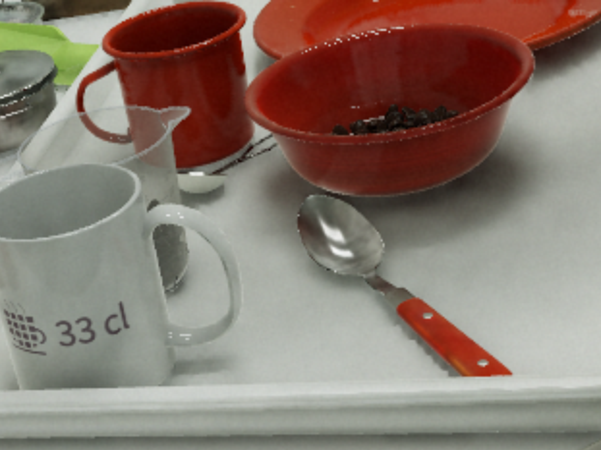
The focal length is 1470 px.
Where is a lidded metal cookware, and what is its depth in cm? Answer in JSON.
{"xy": [37, 64], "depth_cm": 104.4}
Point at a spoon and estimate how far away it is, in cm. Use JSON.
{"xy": [346, 230], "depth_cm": 78.5}
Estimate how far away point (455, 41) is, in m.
0.89
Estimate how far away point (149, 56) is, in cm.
87.9
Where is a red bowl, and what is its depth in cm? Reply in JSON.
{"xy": [472, 64], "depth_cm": 87.8}
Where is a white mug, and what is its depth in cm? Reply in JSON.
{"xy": [85, 248], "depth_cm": 65.9}
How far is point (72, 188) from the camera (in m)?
0.73
